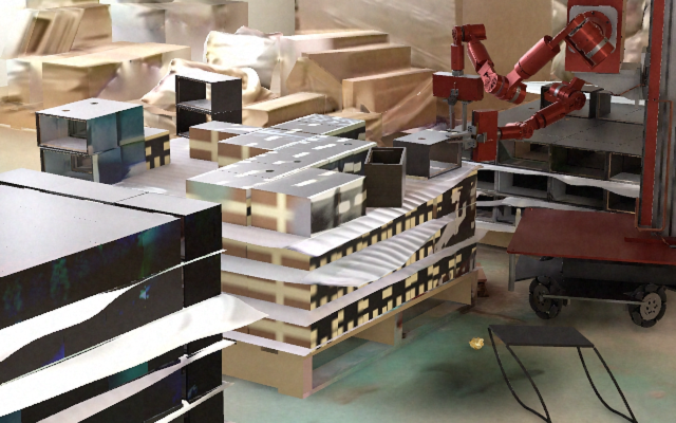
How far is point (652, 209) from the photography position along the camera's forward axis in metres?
4.713

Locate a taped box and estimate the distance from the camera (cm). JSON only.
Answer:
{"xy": [157, 147], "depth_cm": 475.6}

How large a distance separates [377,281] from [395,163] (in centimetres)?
37.7

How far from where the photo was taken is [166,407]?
11.054 ft

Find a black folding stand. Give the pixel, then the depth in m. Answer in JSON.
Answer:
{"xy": [538, 335], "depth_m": 3.998}

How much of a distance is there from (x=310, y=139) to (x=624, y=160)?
50.93 inches

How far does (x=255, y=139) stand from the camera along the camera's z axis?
4674 mm

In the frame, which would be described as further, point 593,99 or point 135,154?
point 593,99

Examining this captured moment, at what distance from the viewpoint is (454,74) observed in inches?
184.66

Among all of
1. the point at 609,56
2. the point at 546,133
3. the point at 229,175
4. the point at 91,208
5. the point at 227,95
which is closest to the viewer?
the point at 91,208

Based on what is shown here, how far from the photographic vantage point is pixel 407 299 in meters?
4.505

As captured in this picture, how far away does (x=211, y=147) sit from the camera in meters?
4.826

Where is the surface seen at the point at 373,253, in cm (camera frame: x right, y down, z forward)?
(10.1, 11.9, 421.0)

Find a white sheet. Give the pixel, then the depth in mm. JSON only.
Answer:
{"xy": [332, 306], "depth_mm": 4119}

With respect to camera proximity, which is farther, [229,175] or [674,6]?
[674,6]

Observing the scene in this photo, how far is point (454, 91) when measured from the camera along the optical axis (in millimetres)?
4693

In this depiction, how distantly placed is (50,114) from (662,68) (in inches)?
75.34

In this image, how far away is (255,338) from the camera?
416.8 centimetres

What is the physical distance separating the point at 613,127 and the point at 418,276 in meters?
1.423

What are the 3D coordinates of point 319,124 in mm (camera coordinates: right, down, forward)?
(-62, -290, 4893)
